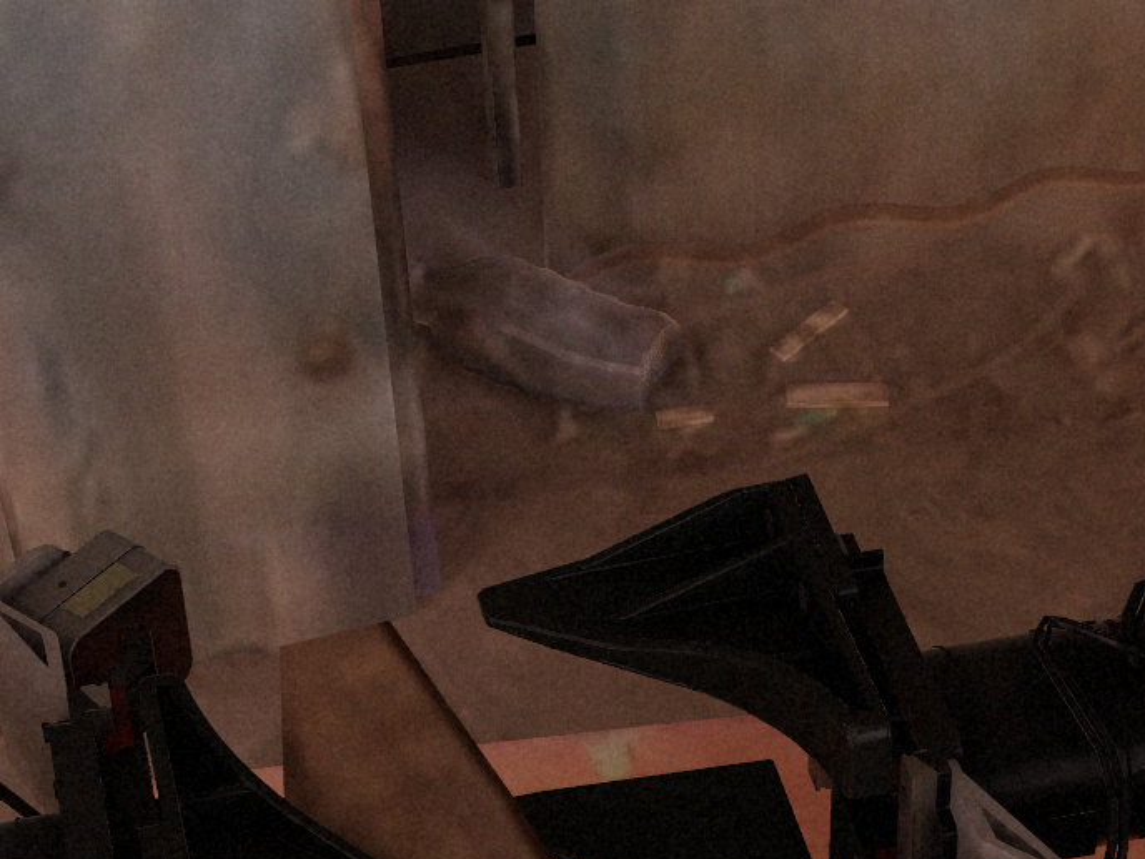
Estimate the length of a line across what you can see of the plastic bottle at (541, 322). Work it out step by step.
Real size ≈ 4.9 cm
Endpoints: (516, 389), (560, 275)
Size in pixels = √((560 - 516)² + (389 - 275)²) = 122 px
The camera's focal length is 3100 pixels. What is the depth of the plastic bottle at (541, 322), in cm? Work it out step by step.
Depth = focal length · real size / size in pixels = 3100 · 4.9 / 122 = 124.5 cm
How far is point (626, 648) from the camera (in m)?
0.755
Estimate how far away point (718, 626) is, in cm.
76.3
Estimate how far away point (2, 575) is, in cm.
77.3
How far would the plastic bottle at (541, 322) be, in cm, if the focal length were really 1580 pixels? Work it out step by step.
Depth = focal length · real size / size in pixels = 1580 · 4.9 / 122 = 63.5 cm
